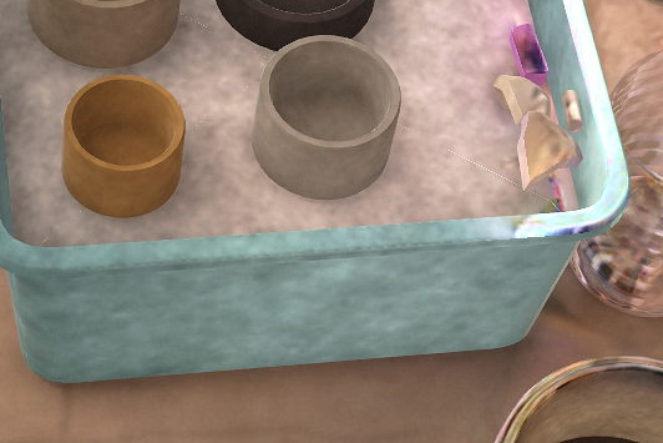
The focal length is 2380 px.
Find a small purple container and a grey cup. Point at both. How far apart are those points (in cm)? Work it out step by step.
Small purple container: pixel (535, 60), depth ≈ 127.4 cm
Grey cup: pixel (308, 144), depth ≈ 117.5 cm
Gap in the image plane ≈ 12.6 cm
Depth gap = 127.4 - 117.5 = 9.9 cm
Total distance = √(gap in the image plane² + depth gap²) = √(12.6² + 9.9²) = 16.0 cm
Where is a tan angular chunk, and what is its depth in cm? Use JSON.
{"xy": [547, 139], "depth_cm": 121.1}
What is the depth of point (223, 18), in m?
1.270
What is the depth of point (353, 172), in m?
1.197
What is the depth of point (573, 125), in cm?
123.4
